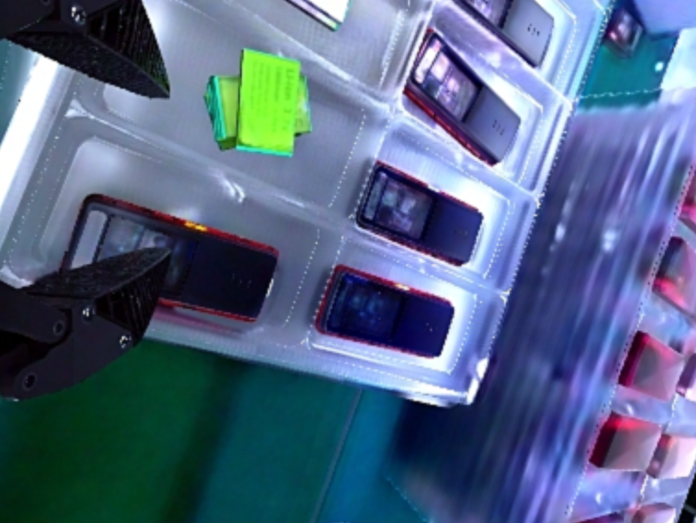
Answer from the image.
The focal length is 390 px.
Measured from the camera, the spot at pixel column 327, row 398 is forty-two centimetres away.
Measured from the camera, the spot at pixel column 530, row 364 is forty centimetres away.
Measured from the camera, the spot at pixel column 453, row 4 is twenty-eight centimetres away.
